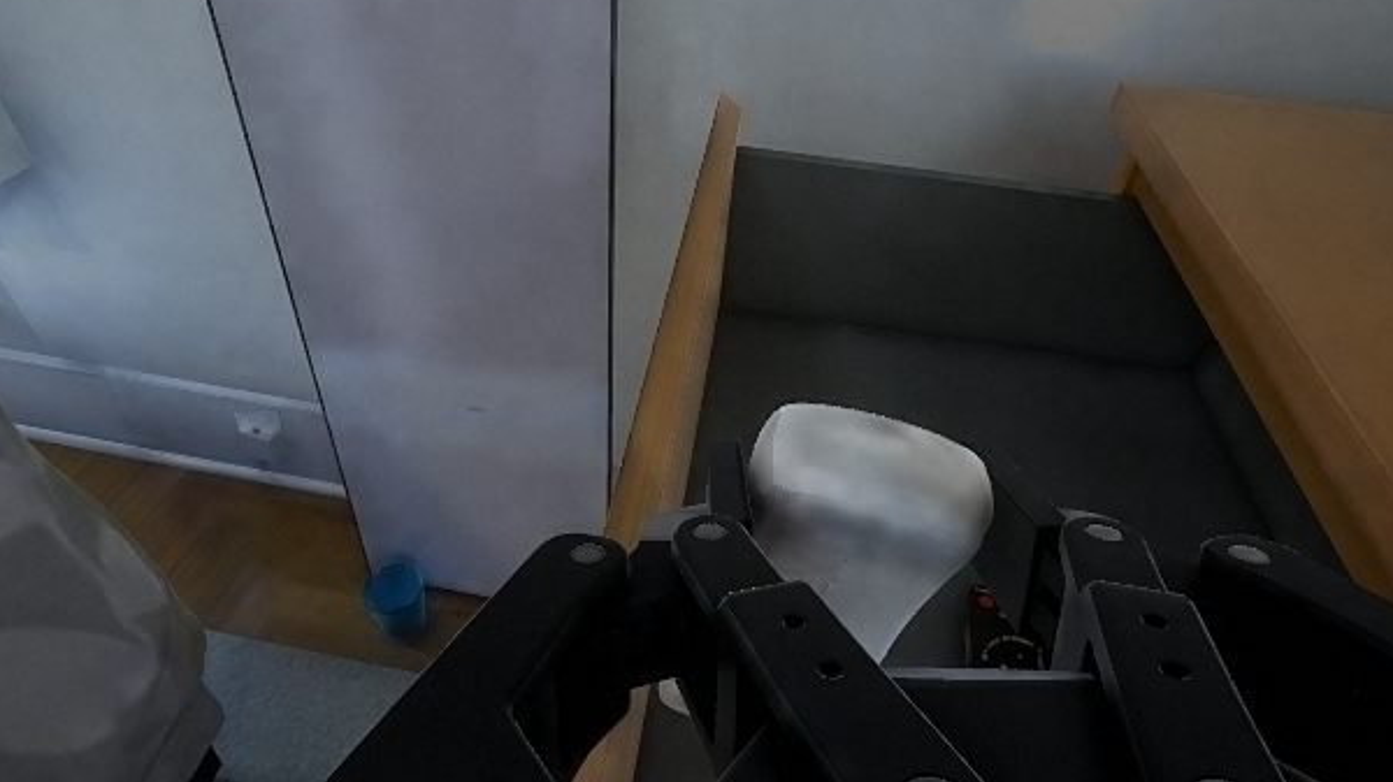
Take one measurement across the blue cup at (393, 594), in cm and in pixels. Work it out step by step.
Physical span: about 9.8 cm
Edge pixels: (393, 563), (393, 640)
Span in the image = 640 - 563 = 77 px
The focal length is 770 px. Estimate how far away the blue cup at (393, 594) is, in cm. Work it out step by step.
Depth = focal length * physical span / span in the image = 770 * 9.8 / 77 = 98.0 cm
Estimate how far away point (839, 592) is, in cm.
16.6
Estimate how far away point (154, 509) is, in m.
1.155
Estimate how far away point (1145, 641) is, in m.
0.087
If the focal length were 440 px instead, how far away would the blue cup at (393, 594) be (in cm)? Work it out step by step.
Depth = focal length * physical span / span in the image = 440 * 9.8 / 77 = 56.0 cm
